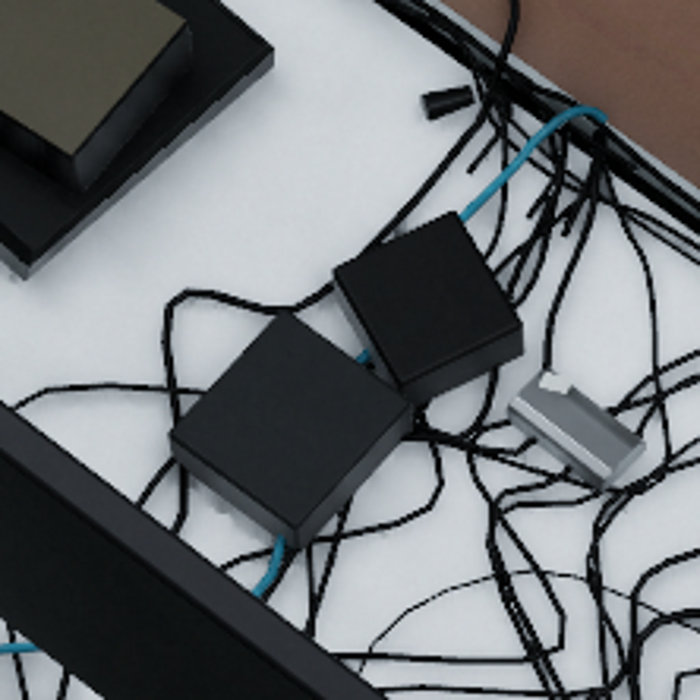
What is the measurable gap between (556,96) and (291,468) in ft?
1.304

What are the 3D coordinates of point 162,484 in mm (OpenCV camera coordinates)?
(-145, 103, 4497)

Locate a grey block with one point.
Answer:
[559, 424]

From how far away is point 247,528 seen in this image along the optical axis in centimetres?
447.7

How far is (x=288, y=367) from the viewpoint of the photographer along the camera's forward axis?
176.37 inches

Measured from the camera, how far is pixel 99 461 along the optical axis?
14.792 feet

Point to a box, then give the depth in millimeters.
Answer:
(99, 39), 4537 millimeters

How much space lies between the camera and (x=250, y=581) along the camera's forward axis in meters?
4.457

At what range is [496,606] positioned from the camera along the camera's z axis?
443.8cm

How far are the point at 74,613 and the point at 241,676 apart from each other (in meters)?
0.219

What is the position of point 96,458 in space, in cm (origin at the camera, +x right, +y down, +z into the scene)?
(-19.6, 8.4, 451.0)

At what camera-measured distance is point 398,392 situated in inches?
175.82

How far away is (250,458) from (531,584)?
0.235 metres

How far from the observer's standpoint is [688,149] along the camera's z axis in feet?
15.062

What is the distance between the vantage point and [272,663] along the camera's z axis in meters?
3.905
